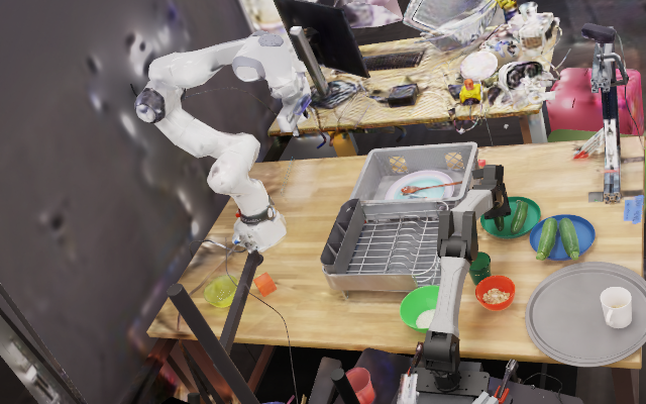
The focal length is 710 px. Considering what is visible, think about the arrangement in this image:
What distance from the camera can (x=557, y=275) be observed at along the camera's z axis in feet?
6.595

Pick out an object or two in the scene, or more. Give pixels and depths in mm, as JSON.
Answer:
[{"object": "bright green bowl", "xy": [423, 300], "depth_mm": 2074}, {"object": "cutlery caddy", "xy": [334, 264], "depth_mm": 2141}, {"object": "red bowl", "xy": [501, 284], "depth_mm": 2031}, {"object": "large green zucchini", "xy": [549, 224], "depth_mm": 2118}, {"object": "grey dish rack", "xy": [399, 243], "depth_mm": 2297}]

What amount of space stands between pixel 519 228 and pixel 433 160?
45.7 centimetres

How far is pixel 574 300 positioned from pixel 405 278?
0.465 meters

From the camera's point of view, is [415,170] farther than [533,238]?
Yes

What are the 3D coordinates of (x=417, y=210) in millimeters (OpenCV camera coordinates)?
(305, 28, 2307)

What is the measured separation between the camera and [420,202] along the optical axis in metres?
2.276

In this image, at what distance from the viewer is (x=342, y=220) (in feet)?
7.661

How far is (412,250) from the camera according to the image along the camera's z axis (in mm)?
2255

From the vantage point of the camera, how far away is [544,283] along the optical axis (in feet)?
6.571

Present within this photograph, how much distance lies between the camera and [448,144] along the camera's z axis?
2.460 metres

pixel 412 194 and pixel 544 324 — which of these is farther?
pixel 412 194

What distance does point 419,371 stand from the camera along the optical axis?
72.88 inches

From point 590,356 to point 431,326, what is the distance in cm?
41.4

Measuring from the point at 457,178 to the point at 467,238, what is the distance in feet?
2.385

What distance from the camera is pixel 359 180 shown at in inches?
97.56

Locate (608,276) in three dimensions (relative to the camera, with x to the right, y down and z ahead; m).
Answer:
(0.782, 0.203, 1.958)

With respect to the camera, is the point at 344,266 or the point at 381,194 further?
the point at 381,194
